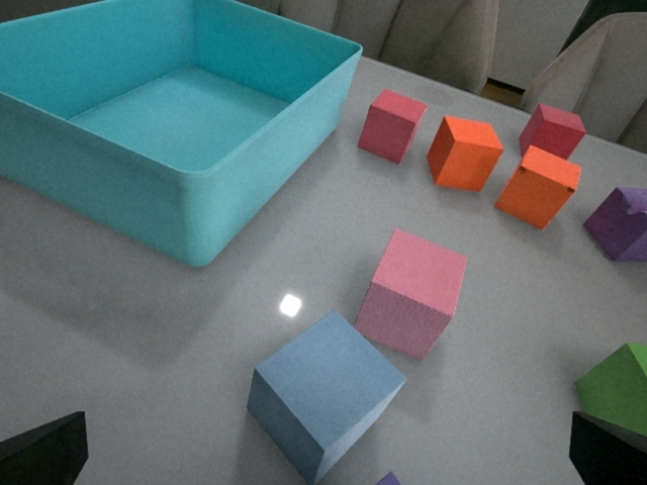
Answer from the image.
Give me the range from the camera to the blue block seen at (295, 396). Tell me briefly.
It's roughly 20.0 cm from the lens.
How far is pixel (618, 355) from me, looking through this camera? Tell me briefly.
The depth is 27.2 cm.
Find the distance between the blue block seen at (295, 396) and the pink block seen at (400, 278). Tell me briefly.
I get 11.1 cm.
